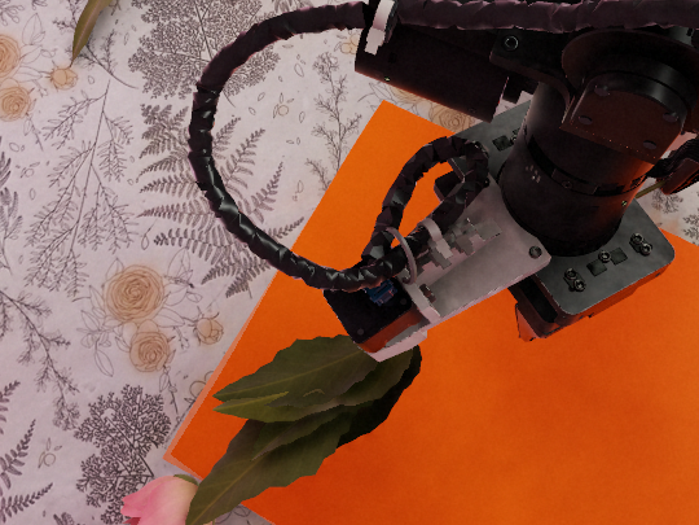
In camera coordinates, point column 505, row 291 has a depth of 71.6cm.
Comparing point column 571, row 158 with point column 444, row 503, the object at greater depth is point column 444, row 503.
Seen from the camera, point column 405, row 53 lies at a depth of 42.7cm.
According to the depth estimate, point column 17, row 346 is 74.9cm from the camera.
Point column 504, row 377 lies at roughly 69.6cm from the camera.
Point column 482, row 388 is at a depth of 69.6cm.
